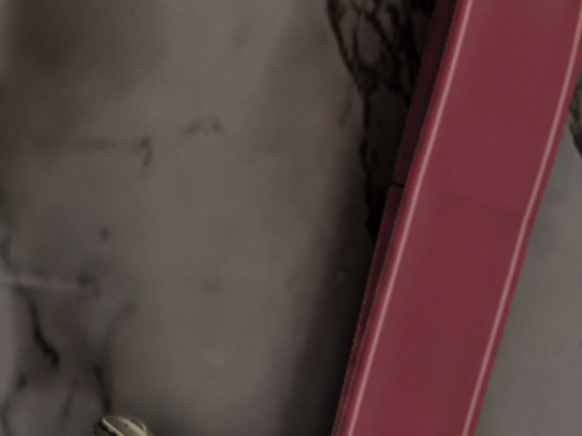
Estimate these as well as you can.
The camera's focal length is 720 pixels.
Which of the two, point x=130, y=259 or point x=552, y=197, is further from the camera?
Point x=552, y=197, I'd say.
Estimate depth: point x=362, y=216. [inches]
4 inches.
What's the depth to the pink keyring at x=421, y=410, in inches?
Around 3 inches.
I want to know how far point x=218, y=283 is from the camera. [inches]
It's roughly 4 inches from the lens.
